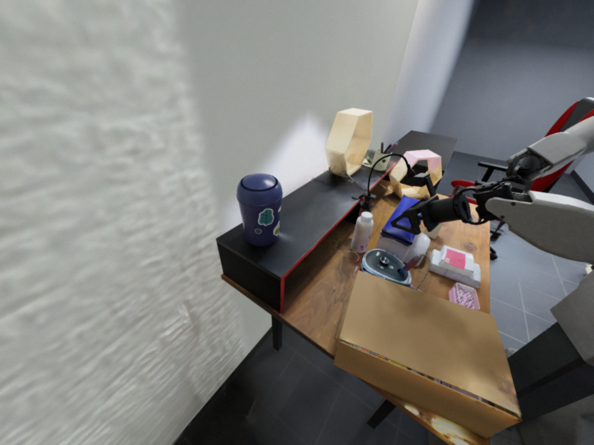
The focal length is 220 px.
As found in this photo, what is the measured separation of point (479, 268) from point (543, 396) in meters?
0.42

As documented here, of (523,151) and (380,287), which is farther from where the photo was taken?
(523,151)

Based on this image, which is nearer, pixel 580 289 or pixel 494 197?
pixel 494 197

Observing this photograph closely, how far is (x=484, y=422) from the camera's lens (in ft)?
1.42

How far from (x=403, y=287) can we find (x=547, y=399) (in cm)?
66.1

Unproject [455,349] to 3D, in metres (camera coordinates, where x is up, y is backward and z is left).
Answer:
(-0.274, -0.481, -0.343)

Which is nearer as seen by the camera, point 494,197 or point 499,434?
point 494,197

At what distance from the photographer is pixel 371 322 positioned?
0.52 meters

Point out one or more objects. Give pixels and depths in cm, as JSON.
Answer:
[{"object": "large white bottle", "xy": [360, 226], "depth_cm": 80.8}, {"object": "brown cardboard box", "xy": [450, 338], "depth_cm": 49.9}, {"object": "hexagonal shelf", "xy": [356, 153], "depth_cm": 116.7}, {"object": "white cotton pad pack", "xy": [448, 257], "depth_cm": 78.2}, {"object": "black gooseneck lamp", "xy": [356, 196], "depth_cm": 91.8}]

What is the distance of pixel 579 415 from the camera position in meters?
0.74

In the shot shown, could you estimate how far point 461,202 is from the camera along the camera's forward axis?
1.695ft

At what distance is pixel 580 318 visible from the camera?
59.9 cm

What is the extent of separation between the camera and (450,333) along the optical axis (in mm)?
507

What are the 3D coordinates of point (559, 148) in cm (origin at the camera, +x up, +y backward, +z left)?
(22.3, -66.6, -78.5)

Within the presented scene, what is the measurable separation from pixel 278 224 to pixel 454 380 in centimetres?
51.4

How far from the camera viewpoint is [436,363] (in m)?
0.46

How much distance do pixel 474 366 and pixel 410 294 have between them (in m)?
0.18

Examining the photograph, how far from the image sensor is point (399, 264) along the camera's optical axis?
2.394ft
